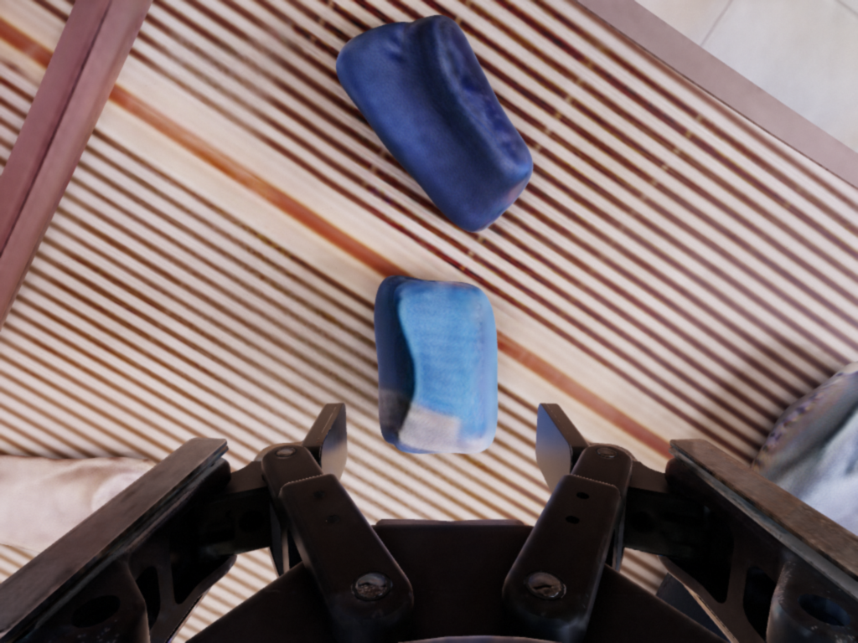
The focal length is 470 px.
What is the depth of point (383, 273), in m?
0.227
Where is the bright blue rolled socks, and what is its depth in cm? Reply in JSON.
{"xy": [456, 397], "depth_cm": 19.3}
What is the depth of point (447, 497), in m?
0.250
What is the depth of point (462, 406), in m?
0.193
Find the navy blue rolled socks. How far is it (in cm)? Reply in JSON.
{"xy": [444, 149], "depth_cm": 18.0}
